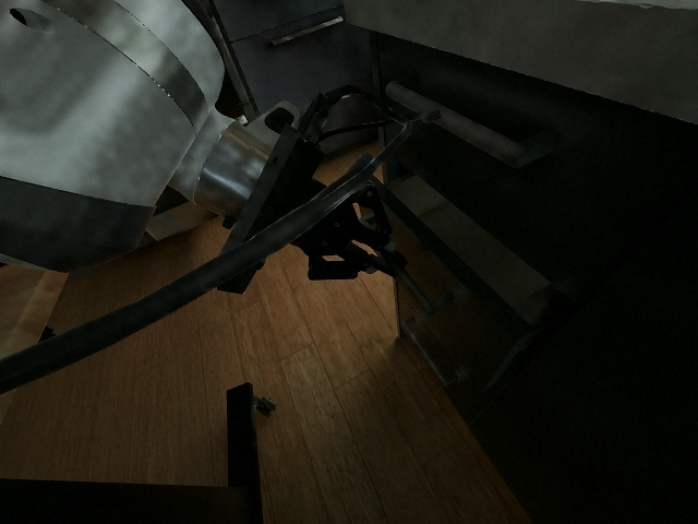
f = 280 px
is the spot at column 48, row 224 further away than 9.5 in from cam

no

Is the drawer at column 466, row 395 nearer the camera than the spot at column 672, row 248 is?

no

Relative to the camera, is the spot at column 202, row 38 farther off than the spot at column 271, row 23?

no

